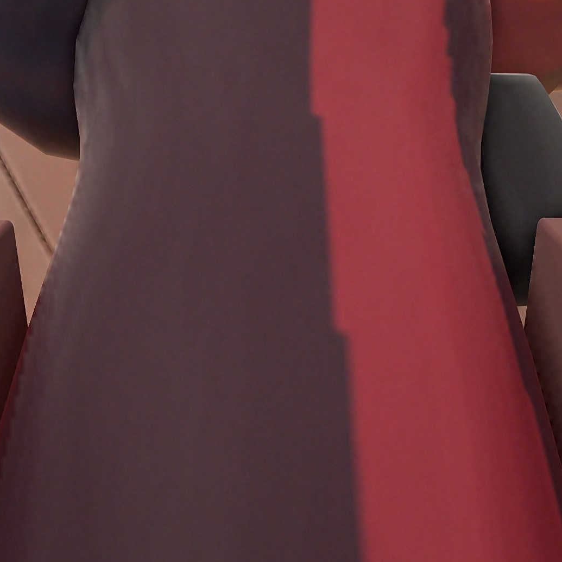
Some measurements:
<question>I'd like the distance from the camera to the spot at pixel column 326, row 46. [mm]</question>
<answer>approx. 77 mm</answer>
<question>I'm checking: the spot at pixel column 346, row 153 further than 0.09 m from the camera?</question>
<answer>no</answer>
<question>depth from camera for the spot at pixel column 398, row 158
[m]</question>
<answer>approx. 0.070 m</answer>
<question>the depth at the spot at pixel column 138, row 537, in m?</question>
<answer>approx. 0.045 m</answer>
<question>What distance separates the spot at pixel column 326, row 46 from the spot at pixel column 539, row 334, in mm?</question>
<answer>approx. 33 mm</answer>
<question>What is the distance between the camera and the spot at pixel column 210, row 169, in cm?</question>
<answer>approx. 6.6 cm</answer>
